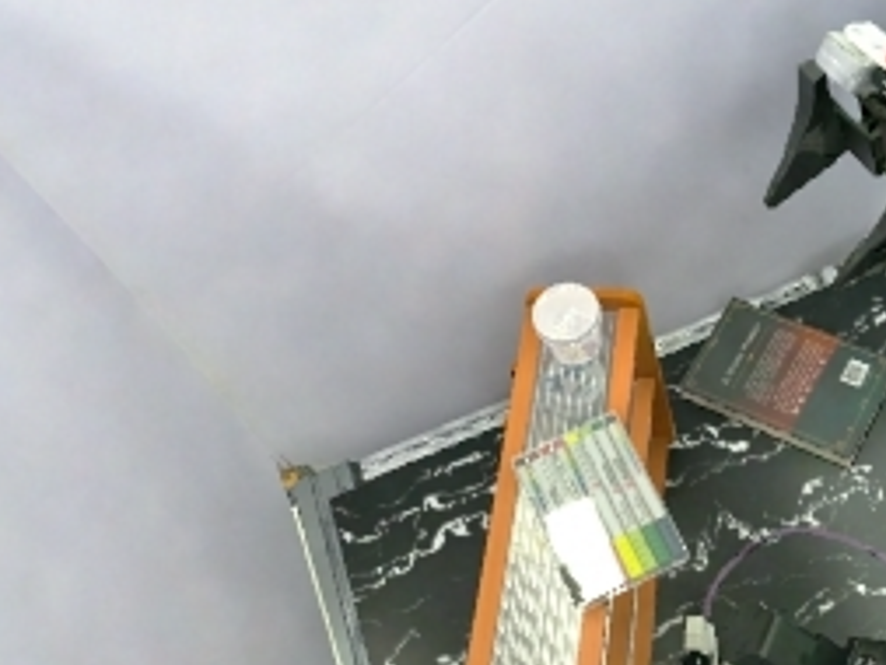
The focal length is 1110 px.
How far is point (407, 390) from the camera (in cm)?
126.7
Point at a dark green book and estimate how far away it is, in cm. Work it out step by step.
Position in the image: (747, 348)
Opposite edges: (703, 343), (875, 416)
Size in pixels = sqrt((875 - 703)^2 + (416 - 343)^2) = 187 px
Real size ≈ 20.9 cm
Distance from the camera = focal length * real size / size in pixels = 1110 * 20.9 / 187 = 124.1 cm
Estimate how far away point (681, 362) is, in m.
1.307
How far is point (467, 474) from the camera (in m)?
1.274
